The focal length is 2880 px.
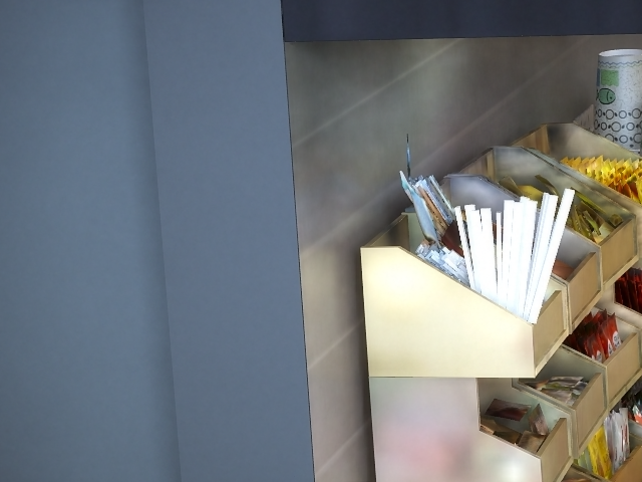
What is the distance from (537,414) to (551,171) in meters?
0.41

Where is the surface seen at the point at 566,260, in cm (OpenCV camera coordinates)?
(25.7, 2.0, 301.7)

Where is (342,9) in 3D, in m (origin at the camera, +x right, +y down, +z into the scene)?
(0.019, -0.203, 2.532)

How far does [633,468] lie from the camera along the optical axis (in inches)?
125.01

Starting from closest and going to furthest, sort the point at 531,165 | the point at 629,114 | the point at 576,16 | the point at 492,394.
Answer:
the point at 576,16 → the point at 492,394 → the point at 531,165 → the point at 629,114

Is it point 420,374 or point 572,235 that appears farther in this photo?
point 572,235

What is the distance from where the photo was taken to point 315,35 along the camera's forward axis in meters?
2.54

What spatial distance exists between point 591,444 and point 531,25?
73.1cm

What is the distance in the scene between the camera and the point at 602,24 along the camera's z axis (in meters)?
2.47

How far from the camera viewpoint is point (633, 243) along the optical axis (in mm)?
3164

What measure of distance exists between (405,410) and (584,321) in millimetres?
452

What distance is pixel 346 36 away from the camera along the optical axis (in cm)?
253.6

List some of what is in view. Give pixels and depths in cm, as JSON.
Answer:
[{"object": "organizer bin", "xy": [446, 333], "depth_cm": 272.7}]

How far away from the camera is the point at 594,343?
309.4cm

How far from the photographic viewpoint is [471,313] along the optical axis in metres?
2.72

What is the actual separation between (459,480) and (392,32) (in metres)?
0.48

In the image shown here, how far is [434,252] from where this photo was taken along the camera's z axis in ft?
9.02

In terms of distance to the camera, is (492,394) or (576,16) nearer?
(576,16)
